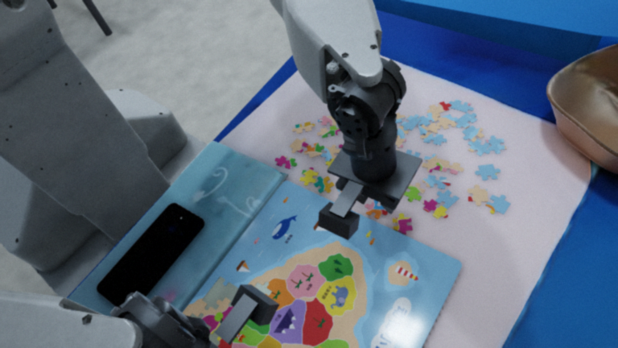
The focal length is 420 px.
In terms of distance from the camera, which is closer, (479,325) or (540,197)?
(479,325)

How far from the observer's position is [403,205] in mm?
634

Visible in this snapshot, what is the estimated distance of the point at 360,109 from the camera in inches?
16.41

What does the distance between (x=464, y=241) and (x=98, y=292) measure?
1.727 feet

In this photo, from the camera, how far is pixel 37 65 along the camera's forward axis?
0.63 metres

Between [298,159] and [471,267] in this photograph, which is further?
[298,159]

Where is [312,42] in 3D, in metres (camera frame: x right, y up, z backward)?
(0.004, 0.135, -0.435)

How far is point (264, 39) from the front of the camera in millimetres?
1801

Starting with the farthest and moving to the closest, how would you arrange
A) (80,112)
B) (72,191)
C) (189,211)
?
(72,191)
(80,112)
(189,211)

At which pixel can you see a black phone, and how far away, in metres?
[170, 224], 0.660 metres

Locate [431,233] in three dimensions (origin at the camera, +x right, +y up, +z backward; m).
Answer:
(0.174, -0.084, -0.600)

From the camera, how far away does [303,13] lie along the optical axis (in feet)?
1.47

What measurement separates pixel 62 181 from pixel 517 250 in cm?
73.3

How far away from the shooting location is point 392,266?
0.58 meters

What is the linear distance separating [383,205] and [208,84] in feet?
4.32

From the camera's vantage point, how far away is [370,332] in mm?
534

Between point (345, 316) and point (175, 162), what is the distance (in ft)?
2.43

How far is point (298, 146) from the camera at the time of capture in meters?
0.73
